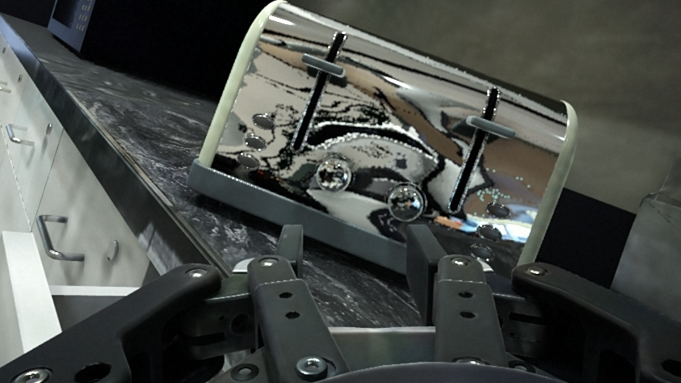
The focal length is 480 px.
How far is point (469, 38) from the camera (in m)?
0.93
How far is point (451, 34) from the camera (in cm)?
96.3
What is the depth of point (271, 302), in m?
0.10
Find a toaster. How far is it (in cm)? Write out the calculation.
Pixel: (490, 144)
Edge pixels: (222, 93), (553, 212)
Span in pixels = √((553 − 222)² + (212 − 93)²) = 352 px
Actual span ≈ 25.5 cm
Distance from the camera = focal length × actual span ÷ span in pixels = 480 × 25.5 ÷ 352 = 34.8 cm
